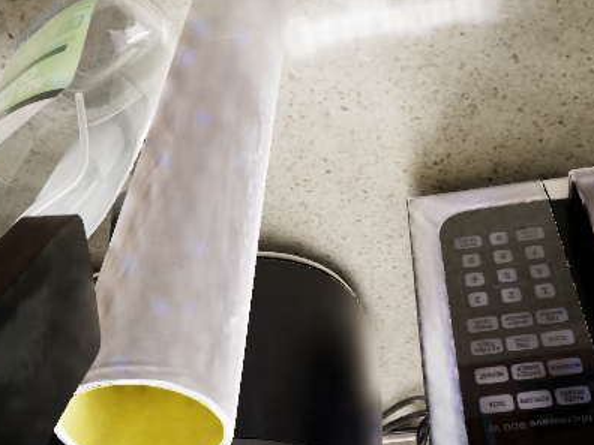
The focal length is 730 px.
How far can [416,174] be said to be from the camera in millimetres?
510

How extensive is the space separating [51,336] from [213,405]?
114mm

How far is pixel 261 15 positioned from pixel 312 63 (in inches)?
4.28

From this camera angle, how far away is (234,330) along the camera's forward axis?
221 mm

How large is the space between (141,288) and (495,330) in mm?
239

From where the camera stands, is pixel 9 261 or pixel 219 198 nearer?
pixel 9 261

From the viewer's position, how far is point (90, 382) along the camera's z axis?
19.6 cm

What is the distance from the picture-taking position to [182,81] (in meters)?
0.30

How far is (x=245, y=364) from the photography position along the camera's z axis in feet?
1.60

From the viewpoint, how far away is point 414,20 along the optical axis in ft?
1.39

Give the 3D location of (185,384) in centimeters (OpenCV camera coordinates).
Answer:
(-2.9, 4.2, 19.6)

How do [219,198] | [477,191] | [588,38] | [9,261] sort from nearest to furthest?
1. [9,261]
2. [219,198]
3. [588,38]
4. [477,191]

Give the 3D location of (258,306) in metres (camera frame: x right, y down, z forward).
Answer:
(-0.026, 0.058, 0.519)

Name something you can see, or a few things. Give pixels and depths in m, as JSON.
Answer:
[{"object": "paper roll", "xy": [161, 342], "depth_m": 0.202}]

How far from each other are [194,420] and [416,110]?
0.29m

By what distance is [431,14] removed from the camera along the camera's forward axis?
42.1 cm

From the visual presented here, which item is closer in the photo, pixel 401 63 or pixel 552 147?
pixel 401 63

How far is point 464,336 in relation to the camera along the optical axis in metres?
0.40
